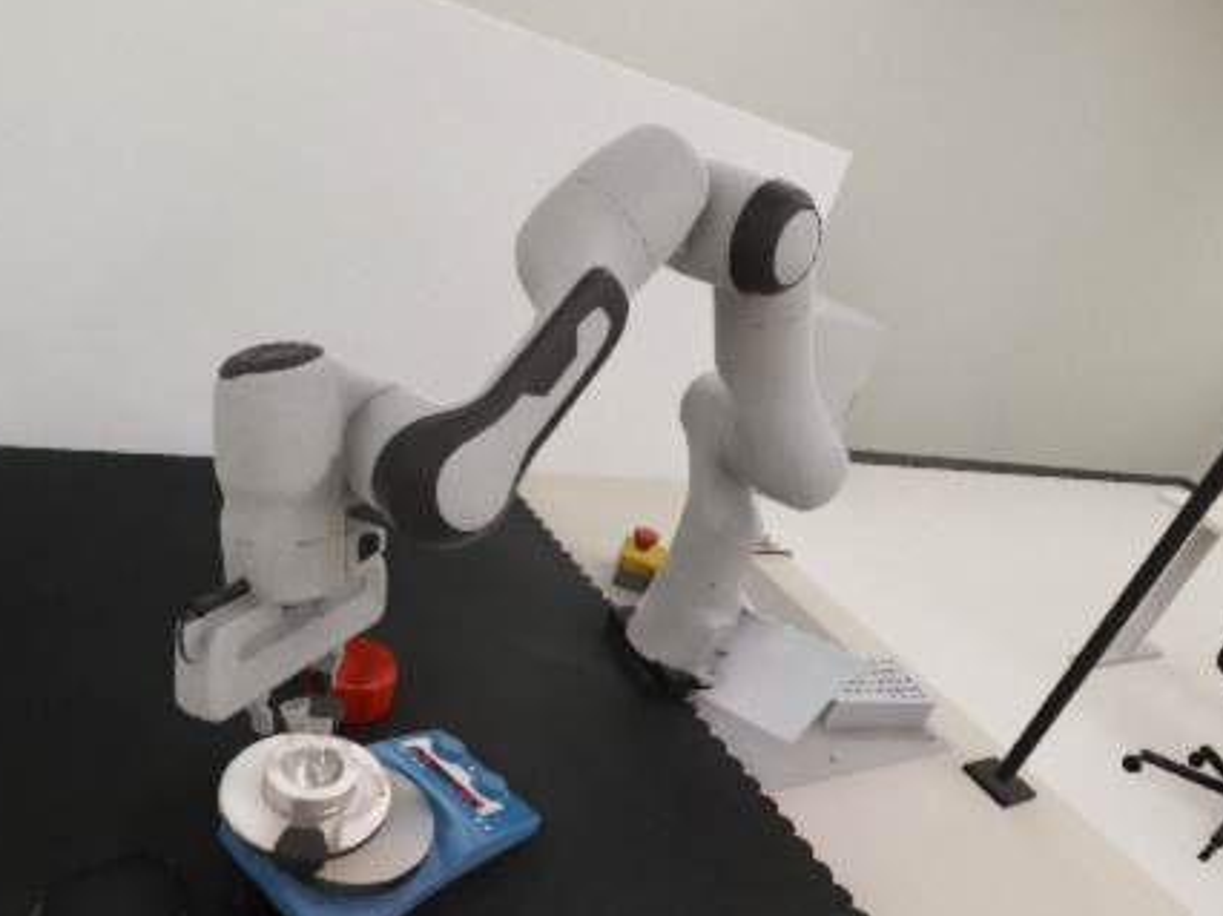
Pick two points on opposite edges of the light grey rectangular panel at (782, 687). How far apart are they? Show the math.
Physical size: about 14.6 cm
Opposite edges: (762, 728), (809, 635)
Size in the image = sqrt((809 - 762)^2 + (728 - 635)^2) = 104 px
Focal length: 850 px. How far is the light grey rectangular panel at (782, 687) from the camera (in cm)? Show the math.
Depth = focal length * physical size / size in the image = 850 * 14.6 / 104 = 119.3 cm
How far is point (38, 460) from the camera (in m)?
1.213
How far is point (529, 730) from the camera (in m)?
1.040
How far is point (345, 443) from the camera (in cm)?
63.1
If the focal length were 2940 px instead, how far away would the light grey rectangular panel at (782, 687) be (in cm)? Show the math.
Depth = focal length * physical size / size in the image = 2940 * 14.6 / 104 = 412.7 cm
